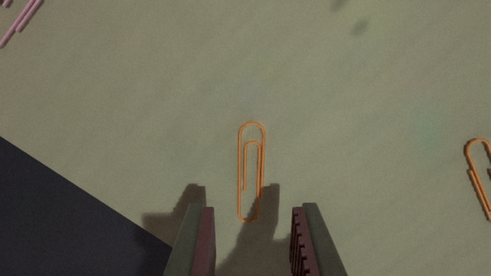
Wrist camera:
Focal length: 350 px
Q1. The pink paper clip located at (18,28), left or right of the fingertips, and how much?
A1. 7.7 cm to the left

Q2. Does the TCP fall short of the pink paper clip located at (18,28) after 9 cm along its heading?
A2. no

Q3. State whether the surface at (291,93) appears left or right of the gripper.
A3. right

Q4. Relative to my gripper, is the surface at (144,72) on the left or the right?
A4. left

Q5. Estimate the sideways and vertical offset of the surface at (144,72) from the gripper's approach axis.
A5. 3.8 cm to the left and 3.8 cm up

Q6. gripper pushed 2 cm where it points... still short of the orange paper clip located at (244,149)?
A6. yes

